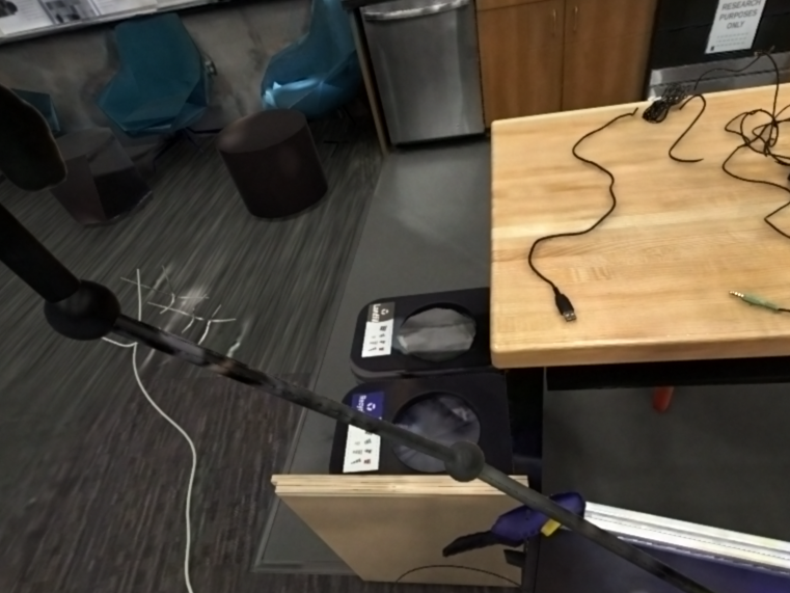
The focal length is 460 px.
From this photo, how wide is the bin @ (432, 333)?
Around 199 mm.
